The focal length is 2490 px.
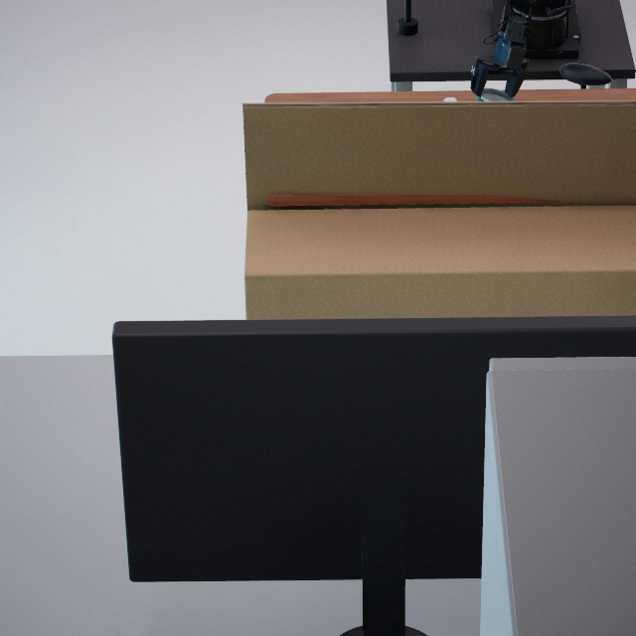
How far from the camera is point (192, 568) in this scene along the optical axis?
9.591ft

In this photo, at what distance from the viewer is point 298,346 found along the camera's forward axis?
2.75 meters

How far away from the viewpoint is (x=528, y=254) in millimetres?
3800

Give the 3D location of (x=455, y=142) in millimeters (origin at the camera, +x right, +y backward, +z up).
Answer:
(213, -3857, 271)

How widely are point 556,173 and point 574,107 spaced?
0.12m

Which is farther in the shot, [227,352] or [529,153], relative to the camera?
[529,153]

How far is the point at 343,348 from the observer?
9.038 feet

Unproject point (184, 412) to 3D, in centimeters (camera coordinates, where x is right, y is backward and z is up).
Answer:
(-15.0, -280.3, -10.7)

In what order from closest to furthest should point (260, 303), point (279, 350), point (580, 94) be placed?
1. point (279, 350)
2. point (260, 303)
3. point (580, 94)

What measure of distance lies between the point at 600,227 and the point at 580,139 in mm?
139

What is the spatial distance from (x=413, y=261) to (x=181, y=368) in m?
1.07

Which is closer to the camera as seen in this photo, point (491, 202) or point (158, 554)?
point (158, 554)

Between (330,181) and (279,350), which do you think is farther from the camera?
(330,181)

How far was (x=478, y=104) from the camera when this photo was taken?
12.525 ft

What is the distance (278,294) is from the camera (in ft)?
12.41

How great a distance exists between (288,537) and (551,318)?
411 millimetres

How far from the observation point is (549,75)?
13.978ft

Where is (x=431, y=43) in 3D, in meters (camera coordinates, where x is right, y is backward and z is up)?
(0.199, -4.350, 0.480)

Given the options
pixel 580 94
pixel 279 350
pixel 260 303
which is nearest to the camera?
pixel 279 350

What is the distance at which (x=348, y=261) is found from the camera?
3.79m

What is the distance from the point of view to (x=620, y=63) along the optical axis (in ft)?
14.03

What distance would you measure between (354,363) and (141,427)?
0.26 m

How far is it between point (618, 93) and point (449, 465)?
149.8 cm
